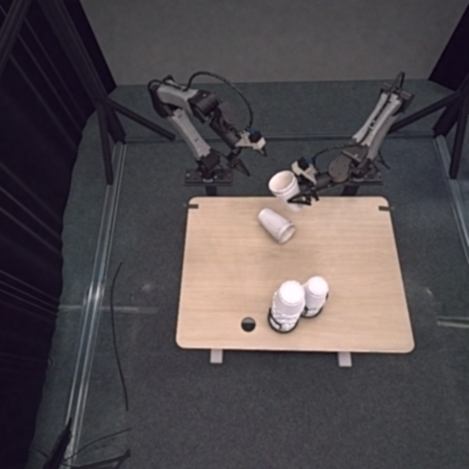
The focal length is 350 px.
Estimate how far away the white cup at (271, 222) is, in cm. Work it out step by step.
Physical span ≈ 7.2 cm
Endpoints: (266, 228), (279, 214)
Span in pixels = sqrt((279 - 266)^2 + (228 - 214)^2) = 19 px
Distance = focal length * physical span / span in pixels = 350 * 7.2 / 19 = 132.6 cm
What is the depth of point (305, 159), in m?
1.08
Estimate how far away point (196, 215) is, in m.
1.41
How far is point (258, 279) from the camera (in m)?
1.28
